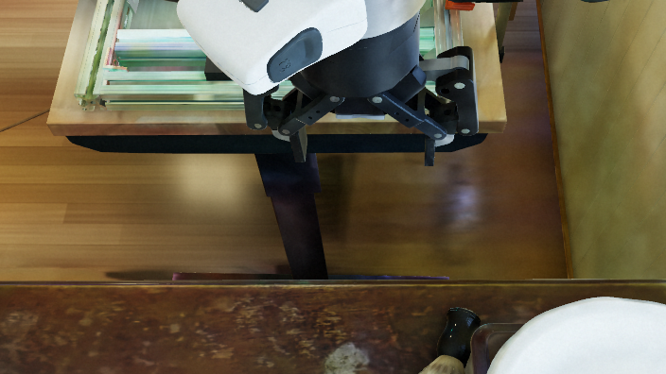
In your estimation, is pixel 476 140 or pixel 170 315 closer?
pixel 170 315

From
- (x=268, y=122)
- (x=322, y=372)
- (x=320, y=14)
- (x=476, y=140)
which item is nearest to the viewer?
(x=320, y=14)

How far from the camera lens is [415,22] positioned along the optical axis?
40.0 cm

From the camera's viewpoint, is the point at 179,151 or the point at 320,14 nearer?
the point at 320,14

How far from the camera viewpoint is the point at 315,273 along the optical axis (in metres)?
1.475

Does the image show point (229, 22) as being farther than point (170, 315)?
No

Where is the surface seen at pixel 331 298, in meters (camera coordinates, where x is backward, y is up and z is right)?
(-0.817, -0.123, -0.002)

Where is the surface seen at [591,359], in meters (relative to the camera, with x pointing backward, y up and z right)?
(-0.632, -0.147, 0.221)

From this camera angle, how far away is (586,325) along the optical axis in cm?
63.2

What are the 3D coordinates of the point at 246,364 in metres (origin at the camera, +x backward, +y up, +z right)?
(-0.784, -0.186, -0.091)

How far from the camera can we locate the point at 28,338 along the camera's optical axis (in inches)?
31.78

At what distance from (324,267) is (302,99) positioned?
1.002 m

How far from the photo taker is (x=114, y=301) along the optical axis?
0.825m

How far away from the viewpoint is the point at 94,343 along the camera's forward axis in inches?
31.57

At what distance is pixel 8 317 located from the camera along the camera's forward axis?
82.0 cm

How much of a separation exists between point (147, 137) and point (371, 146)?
1.015ft

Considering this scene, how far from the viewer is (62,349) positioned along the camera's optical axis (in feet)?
2.623

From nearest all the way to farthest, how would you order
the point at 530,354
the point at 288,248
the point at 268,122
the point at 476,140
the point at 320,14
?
the point at 320,14 → the point at 268,122 → the point at 530,354 → the point at 476,140 → the point at 288,248

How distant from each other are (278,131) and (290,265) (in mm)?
953

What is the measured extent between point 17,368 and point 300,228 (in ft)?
1.938

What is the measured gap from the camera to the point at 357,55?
1.266 feet

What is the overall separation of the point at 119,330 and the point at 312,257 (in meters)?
0.631

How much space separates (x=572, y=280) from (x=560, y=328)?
0.209 metres
